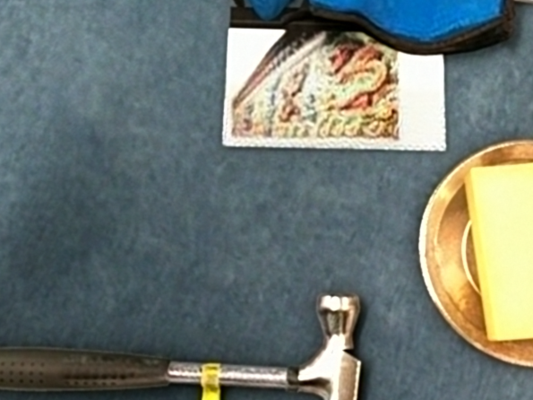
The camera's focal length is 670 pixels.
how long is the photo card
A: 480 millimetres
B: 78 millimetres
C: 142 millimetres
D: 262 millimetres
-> C
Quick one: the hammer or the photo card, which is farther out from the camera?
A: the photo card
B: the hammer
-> A
